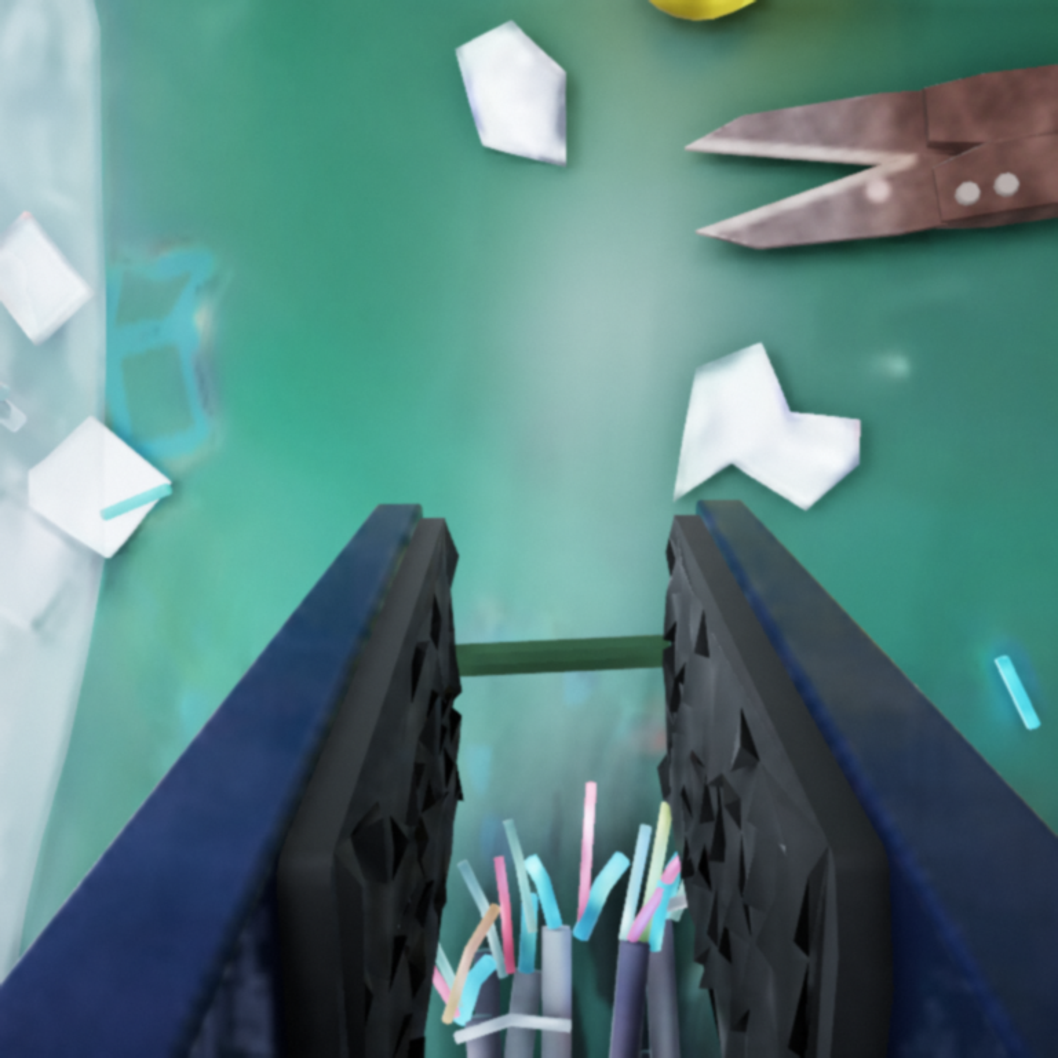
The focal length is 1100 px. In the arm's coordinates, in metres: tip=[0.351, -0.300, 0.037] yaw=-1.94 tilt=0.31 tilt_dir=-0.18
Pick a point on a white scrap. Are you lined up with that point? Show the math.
White scrap: at (524, 112)
Spot straight below the gripper: (582, 617)
Error right in the image ≈ -0.007 m
Error up in the image ≈ 0.077 m
Image right, in the arm's axes = (cos(yaw), sin(yaw)) = (cos(-1.94), sin(-1.94)) = (-0.361, -0.933)
Image up, in the arm's axes = (-sin(yaw), cos(yaw)) = (0.933, -0.361)
Move = error right × image right + error up × image up = -0.007 × (-0.361, -0.933) + 0.077 × (0.933, -0.361) = (0.074, -0.021) m
Target = tip + move = (0.351, -0.300) + (0.074, -0.021) = (0.425, -0.321) m
Distance to move = √(0.074² + (-0.021)²) = 0.077 m
Lined up (within 0.02 m)? 0.077 ≥ 0.02, so no
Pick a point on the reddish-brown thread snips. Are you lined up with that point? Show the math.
Reddish-brown thread snips: at (1009, 148)
Spot straight below the gripper: (582, 617)
Error right in the image ≈ 0.061 m
Error up in the image ≈ 0.066 m
Image right, in the arm's axes = (cos(yaw), sin(yaw)) = (cos(-1.94), sin(-1.94)) = (-0.361, -0.933)
Image up, in the arm's axes = (-sin(yaw), cos(yaw)) = (0.933, -0.361)
Move = error right × image right + error up × image up = 0.061 × (-0.361, -0.933) + 0.066 × (0.933, -0.361) = (0.040, -0.081) m
Target = tip + move = (0.351, -0.300) + (0.040, -0.081) = (0.391, -0.381) m
Distance to move = √(0.040² + (-0.081)²) = 0.090 m
Lined up (within 0.02 m)? 0.090 ≥ 0.02, so no
